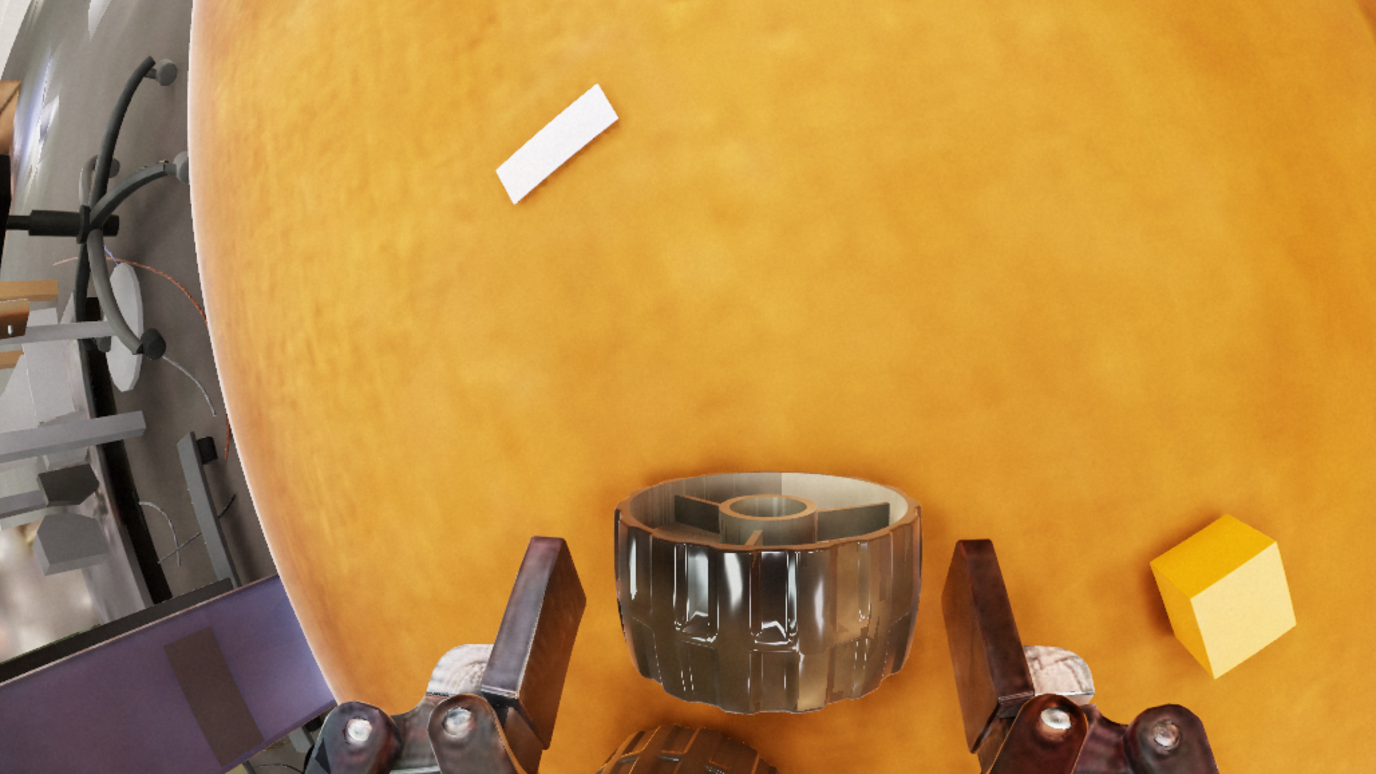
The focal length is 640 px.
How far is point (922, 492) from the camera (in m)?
0.147
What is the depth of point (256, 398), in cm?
19.3
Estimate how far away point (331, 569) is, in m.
0.188
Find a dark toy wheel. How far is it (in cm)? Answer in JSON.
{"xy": [756, 615], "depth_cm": 9.4}
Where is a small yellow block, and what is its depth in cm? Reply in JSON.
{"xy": [1202, 575], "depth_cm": 11.8}
